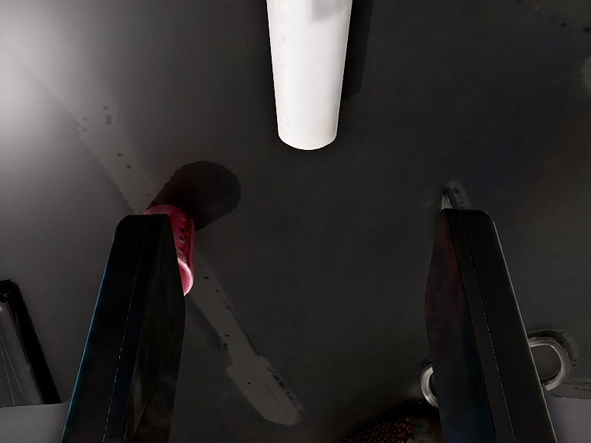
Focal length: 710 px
(1) Estimate the camera's range to the spot at (x=499, y=332). Answer in mm. Number only.
Solution: 75
(2) Along the viewing direction, how far away is the spot at (x=144, y=332) (mm)? Number only.
Solution: 77
(3) Which is closer to the camera if you compare the spot at (x=440, y=367) and the steel scissors located at (x=535, y=341)?
Solution: spot at (x=440, y=367)
(4) Which of the spot at (x=438, y=257) and the spot at (x=101, y=366) is at the greater distance from the camera?
Solution: spot at (x=438, y=257)
(5) How far back from the lens is the spot at (x=529, y=378) (mm)? Number only.
Solution: 71
(6) Estimate the distance between the camera and the spot at (x=122, y=321). Answer in mm. Number only.
Solution: 77
